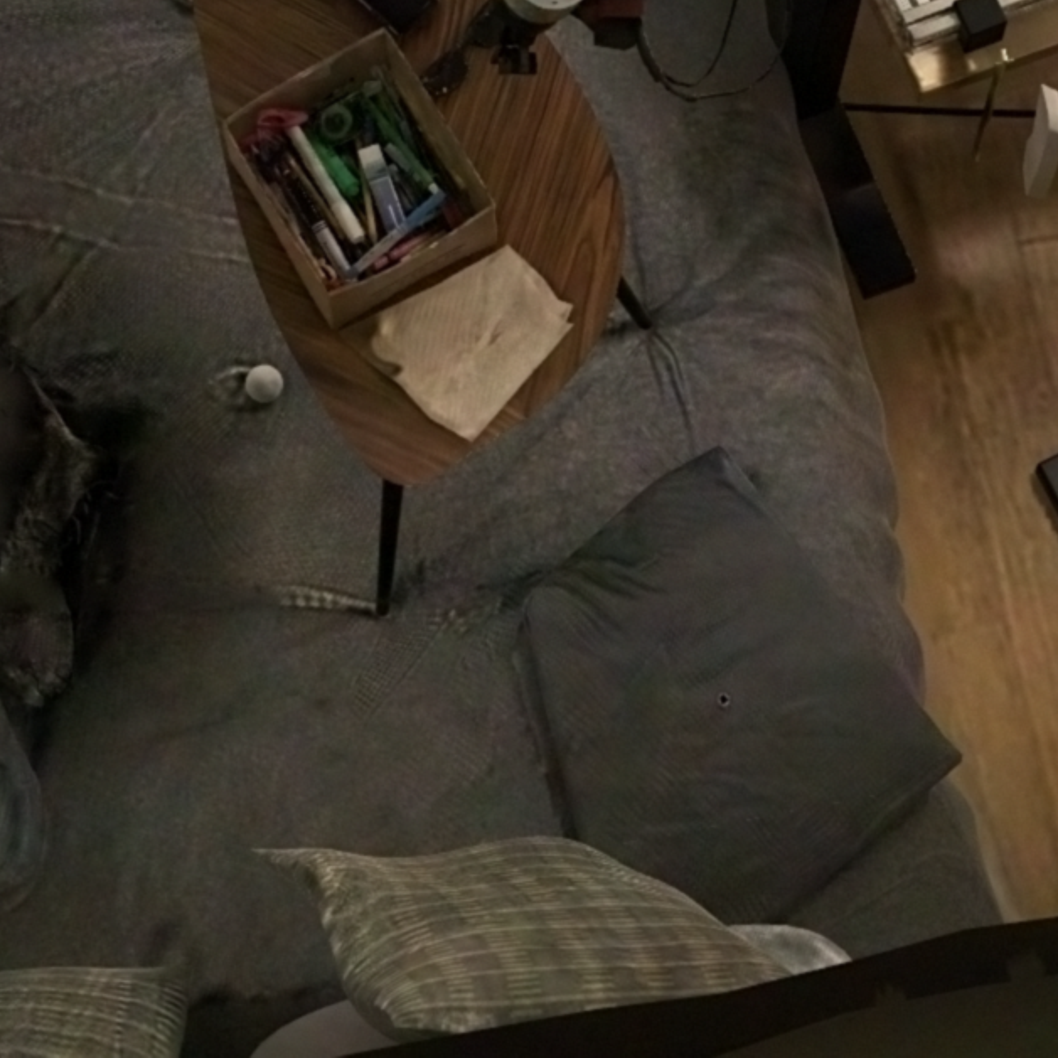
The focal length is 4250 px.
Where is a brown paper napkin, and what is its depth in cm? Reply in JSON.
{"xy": [432, 344], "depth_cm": 441.9}
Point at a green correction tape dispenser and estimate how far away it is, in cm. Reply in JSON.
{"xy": [332, 130], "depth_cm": 442.8}
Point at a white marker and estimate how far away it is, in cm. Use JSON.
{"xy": [351, 229], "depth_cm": 438.9}
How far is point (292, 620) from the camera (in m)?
4.811
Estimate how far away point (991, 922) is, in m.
4.809
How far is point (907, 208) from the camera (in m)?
5.502
